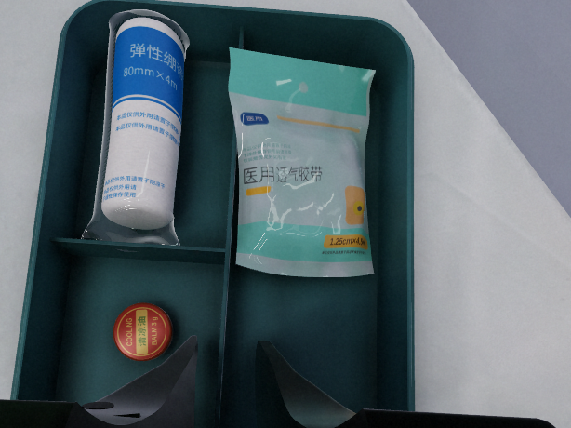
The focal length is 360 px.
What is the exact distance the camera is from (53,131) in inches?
5.86

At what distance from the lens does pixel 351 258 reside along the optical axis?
172 mm

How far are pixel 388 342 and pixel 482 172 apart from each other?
0.11 meters

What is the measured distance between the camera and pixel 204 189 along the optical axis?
182 mm

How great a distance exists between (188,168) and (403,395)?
143mm

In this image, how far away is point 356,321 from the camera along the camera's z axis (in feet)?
0.56

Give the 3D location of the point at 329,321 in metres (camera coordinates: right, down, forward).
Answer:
(0.020, 0.053, 0.167)

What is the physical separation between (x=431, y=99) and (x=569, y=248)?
104mm

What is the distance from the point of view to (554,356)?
18.0cm

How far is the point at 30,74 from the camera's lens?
0.635 feet

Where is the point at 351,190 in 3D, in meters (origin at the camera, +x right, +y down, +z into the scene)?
(0.028, -0.007, 0.177)

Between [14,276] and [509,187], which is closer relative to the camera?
[14,276]

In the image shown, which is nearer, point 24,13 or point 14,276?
point 14,276

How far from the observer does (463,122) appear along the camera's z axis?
0.724 feet

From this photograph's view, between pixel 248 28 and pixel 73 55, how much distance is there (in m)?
0.08

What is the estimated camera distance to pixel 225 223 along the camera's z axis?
17.7cm

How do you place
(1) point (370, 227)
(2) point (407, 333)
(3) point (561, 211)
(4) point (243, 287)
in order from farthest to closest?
(3) point (561, 211) → (1) point (370, 227) → (4) point (243, 287) → (2) point (407, 333)
